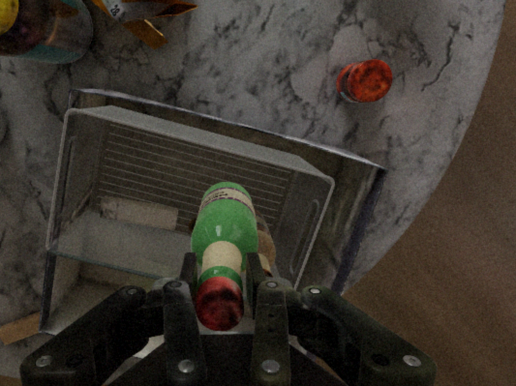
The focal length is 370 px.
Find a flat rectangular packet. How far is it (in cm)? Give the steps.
Location: (149, 217)
Endpoints: (100, 206), (177, 219)
Size in pixels = sqrt((177 - 100)**2 + (219 - 206)**2) = 78 px
Real size ~ 9.7 cm
Distance from the camera = focal length * real size / size in pixels = 370 * 9.7 / 78 = 46.0 cm
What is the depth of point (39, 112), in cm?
45.2
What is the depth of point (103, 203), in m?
0.460
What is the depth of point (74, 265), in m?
0.479
